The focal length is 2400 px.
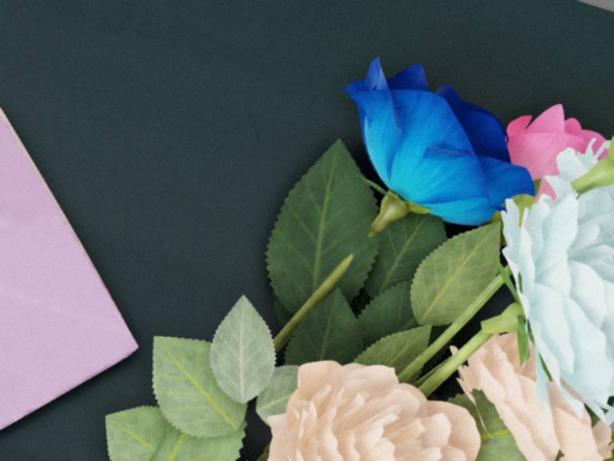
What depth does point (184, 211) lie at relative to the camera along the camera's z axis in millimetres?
872

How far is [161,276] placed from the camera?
0.861 meters

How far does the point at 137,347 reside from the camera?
2.771 ft

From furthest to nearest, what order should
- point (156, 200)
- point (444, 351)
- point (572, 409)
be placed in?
point (156, 200), point (444, 351), point (572, 409)

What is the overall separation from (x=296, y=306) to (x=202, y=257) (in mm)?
42

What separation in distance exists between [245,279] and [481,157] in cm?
10.1

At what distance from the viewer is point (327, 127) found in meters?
0.888

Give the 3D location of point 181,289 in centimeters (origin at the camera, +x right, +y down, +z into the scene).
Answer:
(-4.5, 2.1, 85.9)

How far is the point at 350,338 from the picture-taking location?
825 mm

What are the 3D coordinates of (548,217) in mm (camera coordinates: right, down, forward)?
(77, -4, 762)

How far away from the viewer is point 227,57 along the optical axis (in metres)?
0.901

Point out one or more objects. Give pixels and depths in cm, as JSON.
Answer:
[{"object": "pale blue fake peonies", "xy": [554, 250], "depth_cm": 75.2}]

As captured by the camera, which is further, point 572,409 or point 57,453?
point 57,453

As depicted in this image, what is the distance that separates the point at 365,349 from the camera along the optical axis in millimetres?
824

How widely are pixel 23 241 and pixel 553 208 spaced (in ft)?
0.672

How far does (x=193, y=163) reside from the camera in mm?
881

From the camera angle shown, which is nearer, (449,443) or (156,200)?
(449,443)

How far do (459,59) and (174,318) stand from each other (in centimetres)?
15.0
